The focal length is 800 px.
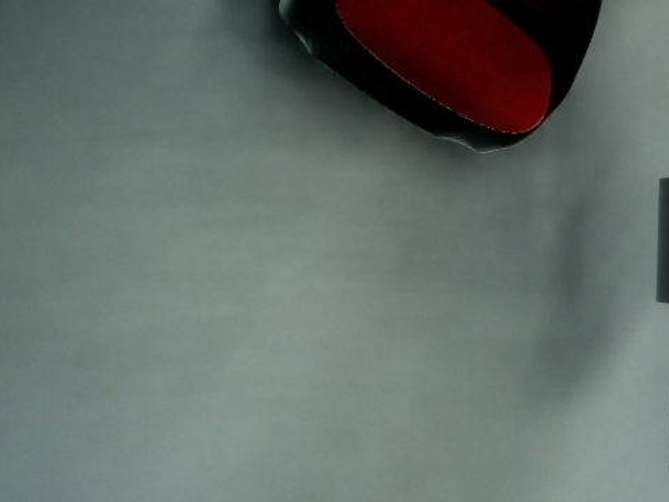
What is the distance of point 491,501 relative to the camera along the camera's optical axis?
175 millimetres

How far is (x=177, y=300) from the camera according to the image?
14.3cm

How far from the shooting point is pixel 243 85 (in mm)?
148

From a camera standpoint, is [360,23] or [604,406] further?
[604,406]

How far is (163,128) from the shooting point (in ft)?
0.463

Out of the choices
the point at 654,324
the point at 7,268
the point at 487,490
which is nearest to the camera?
the point at 7,268

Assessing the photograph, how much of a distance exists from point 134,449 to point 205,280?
3.2 centimetres

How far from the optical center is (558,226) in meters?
0.182

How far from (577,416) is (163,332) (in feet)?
0.326

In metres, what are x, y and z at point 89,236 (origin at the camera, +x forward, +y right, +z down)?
(0.135, -0.041, -0.002)

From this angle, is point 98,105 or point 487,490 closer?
point 98,105

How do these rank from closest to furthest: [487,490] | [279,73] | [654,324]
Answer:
[279,73] < [487,490] < [654,324]

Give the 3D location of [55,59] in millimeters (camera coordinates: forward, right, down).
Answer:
(133, -46, -32)

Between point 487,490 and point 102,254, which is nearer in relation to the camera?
point 102,254

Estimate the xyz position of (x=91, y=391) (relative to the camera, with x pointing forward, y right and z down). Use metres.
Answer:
(0.136, -0.041, 0.024)

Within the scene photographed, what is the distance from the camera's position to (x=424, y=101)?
160 millimetres

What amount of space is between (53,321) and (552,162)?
0.112m

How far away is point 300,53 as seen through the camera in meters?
0.153

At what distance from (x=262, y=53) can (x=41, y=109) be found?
0.041 metres

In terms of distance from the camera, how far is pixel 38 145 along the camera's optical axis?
0.432ft

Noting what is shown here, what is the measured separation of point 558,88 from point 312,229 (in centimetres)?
5.1

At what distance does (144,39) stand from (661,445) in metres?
0.152

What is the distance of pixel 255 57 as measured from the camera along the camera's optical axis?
0.488ft
